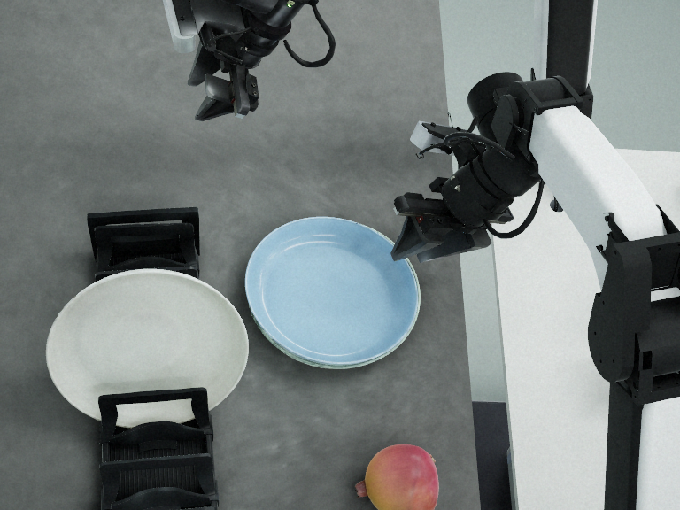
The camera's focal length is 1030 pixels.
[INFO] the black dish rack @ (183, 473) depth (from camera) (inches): 41.5
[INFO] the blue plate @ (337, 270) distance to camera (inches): 47.2
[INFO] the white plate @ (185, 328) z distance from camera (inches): 40.9
